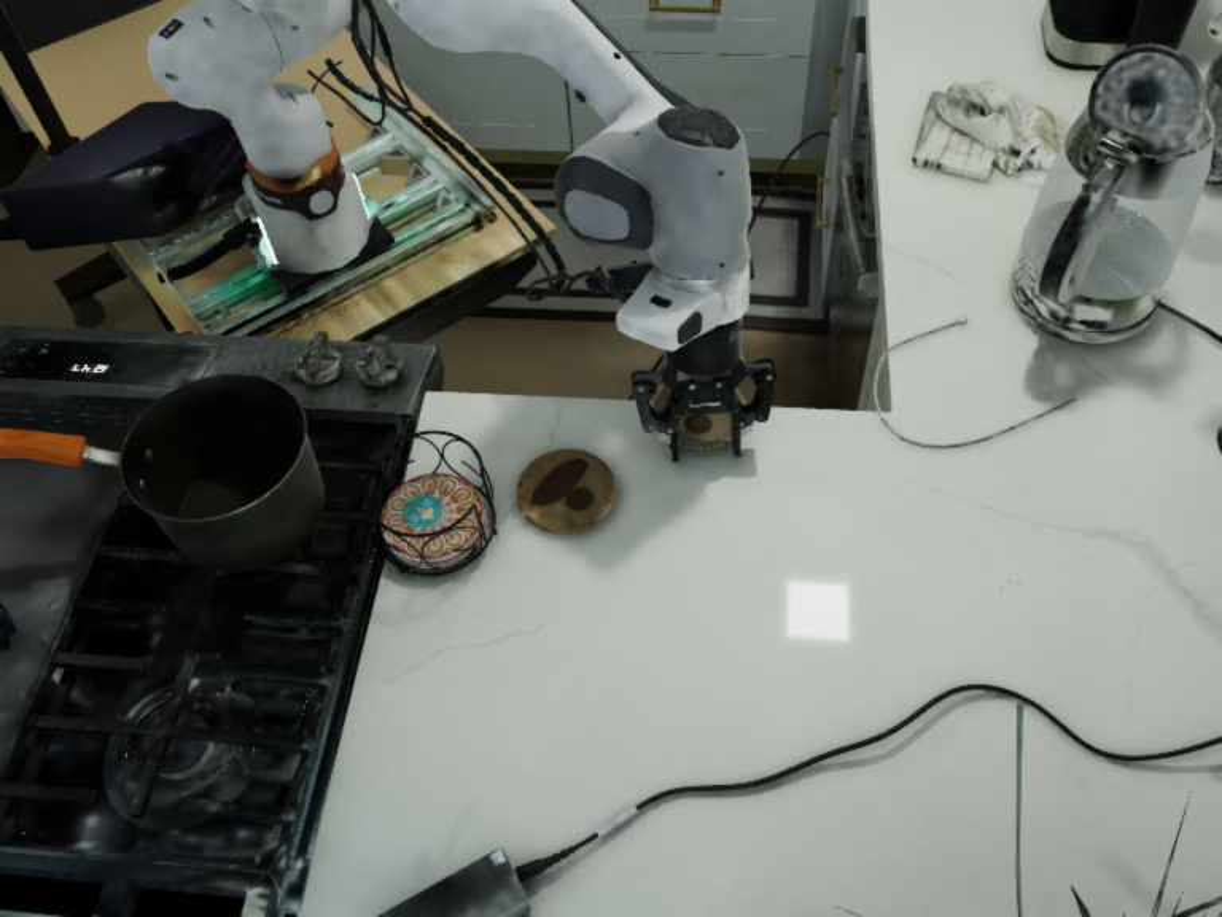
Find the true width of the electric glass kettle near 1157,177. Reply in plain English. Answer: The true width of the electric glass kettle near 1157,177 is 0.5 ft.
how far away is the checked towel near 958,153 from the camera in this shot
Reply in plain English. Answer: The checked towel near 958,153 sits 4.6 ft from the camera.
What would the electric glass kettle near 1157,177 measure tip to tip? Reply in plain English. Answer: The estimate for the length of the electric glass kettle near 1157,177 is 1.0 ft.
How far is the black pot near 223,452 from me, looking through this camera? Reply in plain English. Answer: By my estimate, the black pot near 223,452 is 3.8 ft from the camera.
